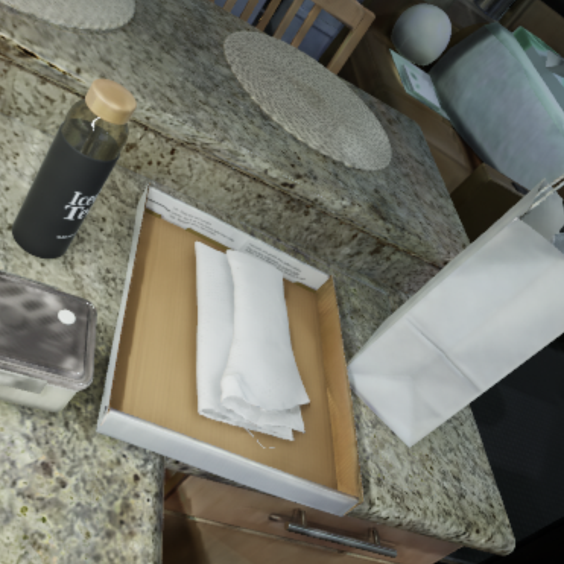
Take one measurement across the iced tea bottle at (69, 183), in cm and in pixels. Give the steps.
Physical size ≈ 6.8 cm
Edge pixels: (40, 167), (95, 198)
Size in pixels = √((95 - 40)² + (198 - 167)²) = 63 px
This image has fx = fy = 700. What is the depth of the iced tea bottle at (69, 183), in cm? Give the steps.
Distance from the camera = focal length × physical size / size in pixels = 700 × 6.8 / 63 = 75.6 cm
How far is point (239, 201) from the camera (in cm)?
111.8
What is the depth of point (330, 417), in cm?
94.6
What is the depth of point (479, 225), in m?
2.746
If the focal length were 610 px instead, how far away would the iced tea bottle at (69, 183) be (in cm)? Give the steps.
Distance from the camera = focal length × physical size / size in pixels = 610 × 6.8 / 63 = 65.8 cm
